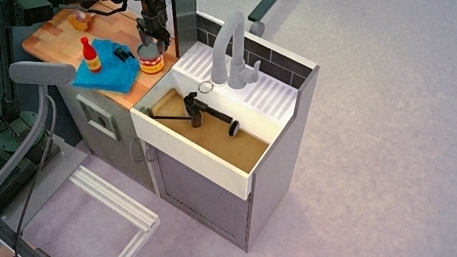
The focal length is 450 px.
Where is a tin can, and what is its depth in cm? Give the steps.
Pixel: (159, 64)
Endpoints: (140, 66), (163, 64)
Span in pixels = √((163 − 140)² + (66 − 64)²) = 23 px
True span ≈ 5.9 cm
Distance = focal length × true span / span in pixels = 450 × 5.9 / 23 = 115.4 cm
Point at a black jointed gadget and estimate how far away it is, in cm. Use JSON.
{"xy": [190, 106], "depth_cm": 115.0}
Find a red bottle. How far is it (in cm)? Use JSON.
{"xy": [87, 49], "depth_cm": 106.6}
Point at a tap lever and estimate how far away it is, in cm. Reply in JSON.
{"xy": [252, 75], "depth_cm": 106.7}
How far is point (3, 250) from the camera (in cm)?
125.4
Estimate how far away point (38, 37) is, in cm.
121.7
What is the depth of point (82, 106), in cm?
128.9
